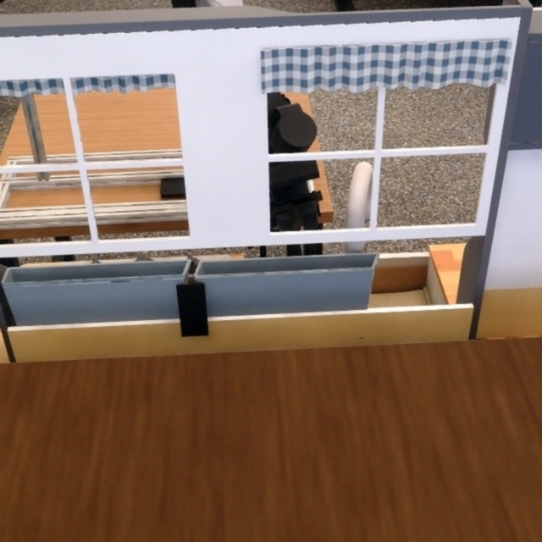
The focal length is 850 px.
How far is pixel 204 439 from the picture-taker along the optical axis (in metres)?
0.945

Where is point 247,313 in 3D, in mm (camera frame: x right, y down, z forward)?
(-32, 60, 1189)

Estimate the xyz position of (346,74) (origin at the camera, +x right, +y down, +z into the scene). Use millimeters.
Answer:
(86, -223, 967)

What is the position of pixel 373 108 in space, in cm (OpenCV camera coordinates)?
(36.8, -58.0, 304.6)

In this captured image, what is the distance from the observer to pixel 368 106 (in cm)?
306.3

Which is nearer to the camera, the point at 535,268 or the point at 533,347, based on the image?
the point at 533,347

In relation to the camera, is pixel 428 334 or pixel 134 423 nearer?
pixel 134 423

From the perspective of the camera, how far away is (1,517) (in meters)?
0.868

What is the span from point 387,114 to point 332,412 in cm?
218.2

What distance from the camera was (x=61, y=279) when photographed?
1.183 metres

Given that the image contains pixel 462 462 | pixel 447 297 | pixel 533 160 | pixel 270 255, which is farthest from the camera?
pixel 270 255

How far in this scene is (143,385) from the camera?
1014 mm

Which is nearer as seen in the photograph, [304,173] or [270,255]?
[304,173]

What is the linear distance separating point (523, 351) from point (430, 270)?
0.438 m

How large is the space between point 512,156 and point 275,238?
1.056 feet

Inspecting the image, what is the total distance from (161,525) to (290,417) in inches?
7.72

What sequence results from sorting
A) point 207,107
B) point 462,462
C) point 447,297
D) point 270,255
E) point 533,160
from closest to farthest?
1. point 462,462
2. point 207,107
3. point 533,160
4. point 447,297
5. point 270,255

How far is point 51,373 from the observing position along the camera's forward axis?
3.388 ft

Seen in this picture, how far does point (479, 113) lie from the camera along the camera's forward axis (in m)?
3.005

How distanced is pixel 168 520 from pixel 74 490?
0.110 m

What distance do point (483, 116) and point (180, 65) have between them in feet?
7.275

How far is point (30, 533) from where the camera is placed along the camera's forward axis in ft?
2.796

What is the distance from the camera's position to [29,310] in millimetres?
1164
